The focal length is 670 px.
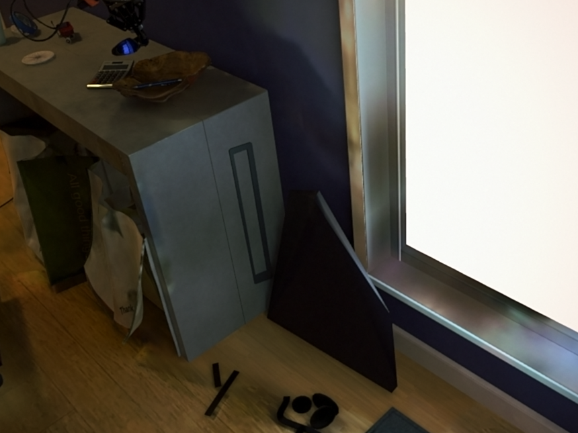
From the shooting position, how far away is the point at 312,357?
2.054 meters

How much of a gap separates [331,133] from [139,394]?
0.965 m

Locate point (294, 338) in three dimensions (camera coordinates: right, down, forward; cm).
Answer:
(1.8, 38.7, 212.4)

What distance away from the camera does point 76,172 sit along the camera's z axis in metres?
2.328

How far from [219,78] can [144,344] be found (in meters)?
0.886

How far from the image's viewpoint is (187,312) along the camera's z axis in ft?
6.561

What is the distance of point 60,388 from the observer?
206.7cm

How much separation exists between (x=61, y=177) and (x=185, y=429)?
99.2 cm

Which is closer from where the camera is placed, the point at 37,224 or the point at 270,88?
the point at 270,88

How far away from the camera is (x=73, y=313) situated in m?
2.333

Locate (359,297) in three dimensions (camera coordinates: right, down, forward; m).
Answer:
(0.192, 0.221, 1.815)

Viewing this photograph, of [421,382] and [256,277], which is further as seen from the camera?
[256,277]

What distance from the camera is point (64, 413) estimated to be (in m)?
1.987

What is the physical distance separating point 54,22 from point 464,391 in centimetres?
193.5

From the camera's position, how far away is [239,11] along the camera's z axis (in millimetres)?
1840

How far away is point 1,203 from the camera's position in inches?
116.19

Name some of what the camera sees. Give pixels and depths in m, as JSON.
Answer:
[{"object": "black sunglasses", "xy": [121, 49], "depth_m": 1.854}, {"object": "bag", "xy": [119, 274], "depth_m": 2.113}, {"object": "brown wooden dish", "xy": [189, 62], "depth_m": 1.989}]

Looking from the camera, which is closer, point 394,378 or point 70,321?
point 394,378
